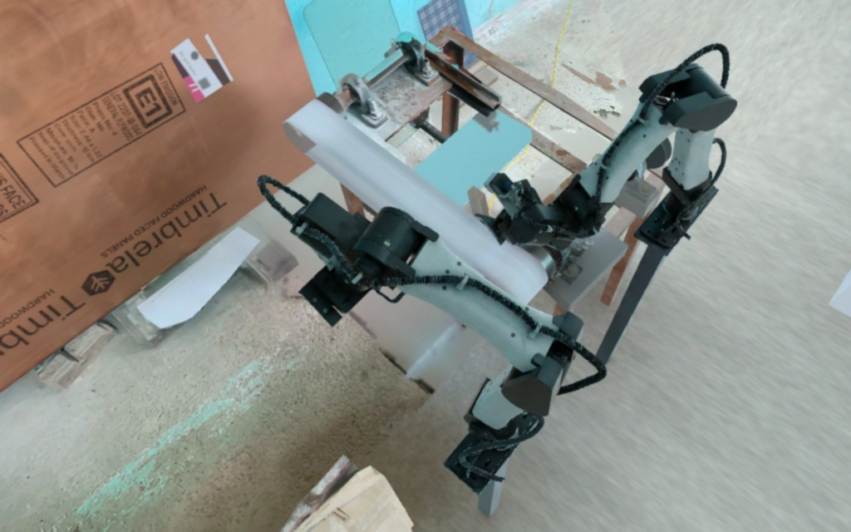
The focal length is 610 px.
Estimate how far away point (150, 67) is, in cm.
174.8
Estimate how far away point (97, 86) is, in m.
1.674
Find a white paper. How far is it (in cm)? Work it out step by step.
Position in the image: (171, 304)
Edges: (151, 322), (257, 238)
Span in pixels = sqrt((257 - 151)^2 + (322 - 238)^2) = 135 px
True span: about 47.2 cm
Distance = focal length * true span / span in pixels = 610 * 47.2 / 135 = 213.3 cm
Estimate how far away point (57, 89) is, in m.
1.605
